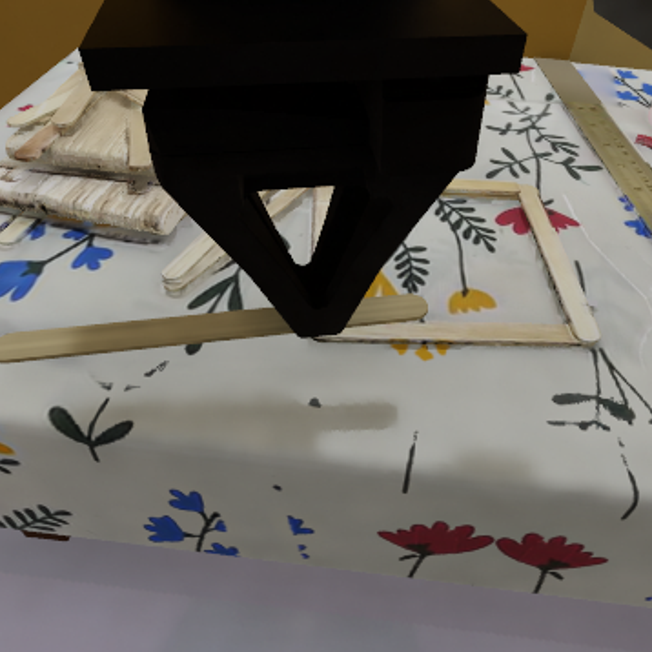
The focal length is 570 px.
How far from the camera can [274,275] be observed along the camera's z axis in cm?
15.8

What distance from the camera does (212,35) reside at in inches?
3.40

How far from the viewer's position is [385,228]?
144 millimetres

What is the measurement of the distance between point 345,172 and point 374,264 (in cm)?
3.3

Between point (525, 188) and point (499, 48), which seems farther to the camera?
point (525, 188)

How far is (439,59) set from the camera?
3.45 inches

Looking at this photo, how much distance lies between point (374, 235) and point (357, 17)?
0.199 ft

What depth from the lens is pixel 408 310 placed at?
7.44 inches

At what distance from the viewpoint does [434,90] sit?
0.102m

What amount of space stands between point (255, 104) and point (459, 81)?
44mm

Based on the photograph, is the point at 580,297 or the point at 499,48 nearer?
the point at 499,48

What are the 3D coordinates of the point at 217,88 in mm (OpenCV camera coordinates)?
(-20, -47, 117)

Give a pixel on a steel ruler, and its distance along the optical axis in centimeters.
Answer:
(618, 152), 34.4 centimeters

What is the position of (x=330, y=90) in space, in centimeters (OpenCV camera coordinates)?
(0.2, -5.2, 12.8)

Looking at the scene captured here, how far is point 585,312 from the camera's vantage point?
236 mm

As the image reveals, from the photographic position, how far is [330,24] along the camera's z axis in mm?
90

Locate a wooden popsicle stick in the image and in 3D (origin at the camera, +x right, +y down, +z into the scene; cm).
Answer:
(250,323), at (-2.3, 0.0, 18.7)

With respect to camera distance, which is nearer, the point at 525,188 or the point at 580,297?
the point at 580,297
